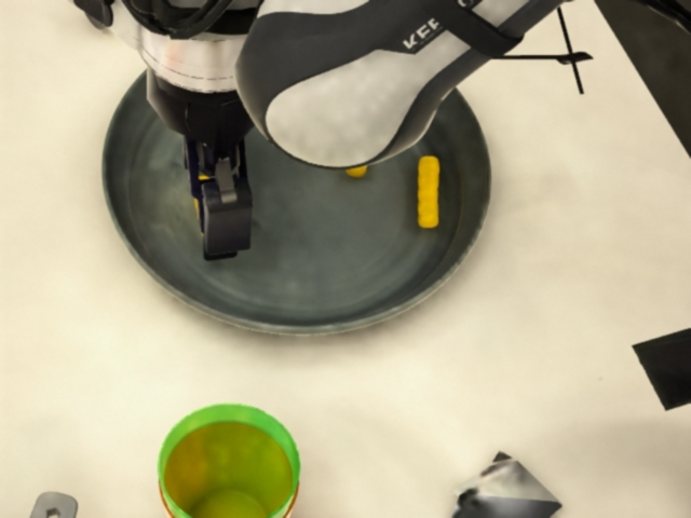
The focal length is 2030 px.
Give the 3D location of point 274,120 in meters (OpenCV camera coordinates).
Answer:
(-0.035, -0.068, 1.003)

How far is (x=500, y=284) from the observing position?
130.8cm

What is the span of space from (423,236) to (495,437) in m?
0.149

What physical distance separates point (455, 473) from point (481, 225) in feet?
0.534

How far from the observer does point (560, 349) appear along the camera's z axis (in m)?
1.283

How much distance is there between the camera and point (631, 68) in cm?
141.6

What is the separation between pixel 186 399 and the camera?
4.087 feet

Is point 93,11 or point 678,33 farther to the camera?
point 678,33

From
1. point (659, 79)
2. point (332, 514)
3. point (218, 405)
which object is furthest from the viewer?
point (659, 79)

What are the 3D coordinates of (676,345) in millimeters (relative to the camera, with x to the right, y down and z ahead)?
(210, 55, 1290)

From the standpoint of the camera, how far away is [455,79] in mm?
974

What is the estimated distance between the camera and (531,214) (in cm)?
134.0

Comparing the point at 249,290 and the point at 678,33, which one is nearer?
the point at 249,290

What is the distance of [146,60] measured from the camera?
114.1 cm

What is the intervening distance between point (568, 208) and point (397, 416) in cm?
19.8

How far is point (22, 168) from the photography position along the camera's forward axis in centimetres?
133.5

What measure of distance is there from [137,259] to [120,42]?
20.9 centimetres

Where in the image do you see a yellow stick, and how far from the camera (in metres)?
[430,215], 1.310 metres
